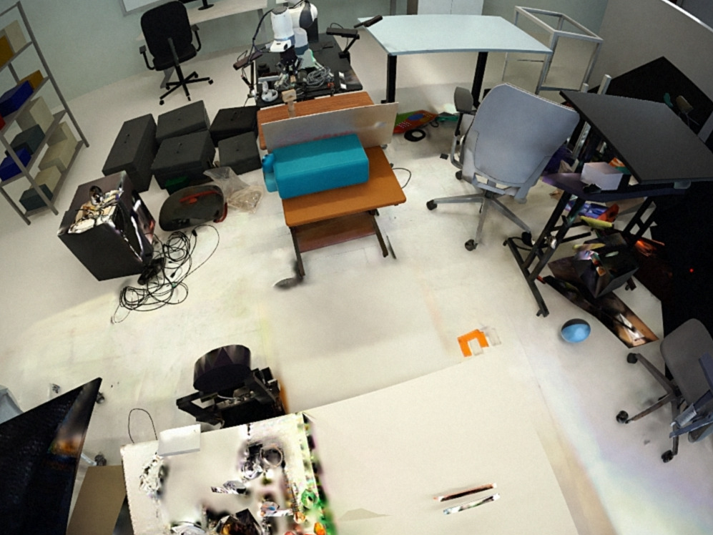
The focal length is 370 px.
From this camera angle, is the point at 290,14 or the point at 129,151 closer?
the point at 290,14

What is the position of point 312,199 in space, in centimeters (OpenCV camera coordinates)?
(-18.9, -29.3, 156.4)

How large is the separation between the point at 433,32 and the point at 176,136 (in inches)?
84.23

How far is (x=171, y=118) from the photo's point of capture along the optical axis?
2.683 meters

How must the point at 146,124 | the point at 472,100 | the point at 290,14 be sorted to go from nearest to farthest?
the point at 290,14
the point at 472,100
the point at 146,124

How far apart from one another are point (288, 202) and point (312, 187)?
126 mm

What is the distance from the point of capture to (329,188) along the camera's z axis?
157.5cm

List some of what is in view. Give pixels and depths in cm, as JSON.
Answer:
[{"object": "rucksack", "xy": [207, 201], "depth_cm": 222.9}, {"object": "teal container", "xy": [294, 162], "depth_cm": 150.8}, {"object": "ball", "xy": [574, 329], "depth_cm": 167.8}, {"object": "grey chair", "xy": [498, 139], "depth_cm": 155.4}]

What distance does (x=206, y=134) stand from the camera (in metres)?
2.542

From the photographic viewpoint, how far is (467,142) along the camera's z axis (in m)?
1.689

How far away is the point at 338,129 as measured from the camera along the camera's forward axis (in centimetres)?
157.1

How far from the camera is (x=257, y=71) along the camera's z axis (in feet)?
6.850

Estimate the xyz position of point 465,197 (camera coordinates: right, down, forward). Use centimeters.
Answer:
(67.8, -43.6, 219.2)

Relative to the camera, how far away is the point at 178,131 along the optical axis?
259.6cm

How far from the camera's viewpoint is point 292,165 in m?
1.496

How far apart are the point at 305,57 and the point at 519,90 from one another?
1286mm

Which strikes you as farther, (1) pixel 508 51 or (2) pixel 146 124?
(2) pixel 146 124

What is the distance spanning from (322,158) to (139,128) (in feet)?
6.797
